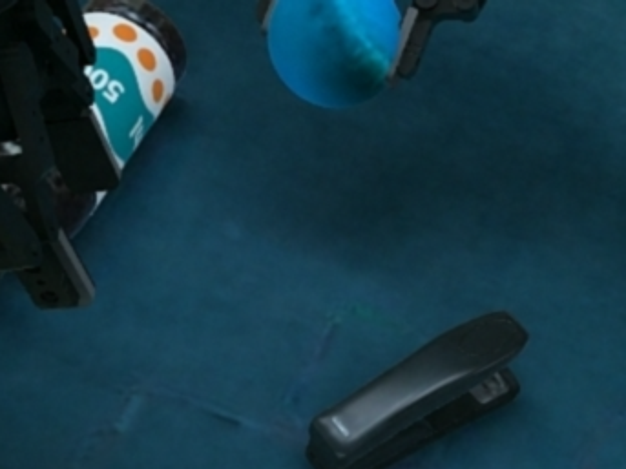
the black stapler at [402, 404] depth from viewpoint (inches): 21.5
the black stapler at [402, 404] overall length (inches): 4.8
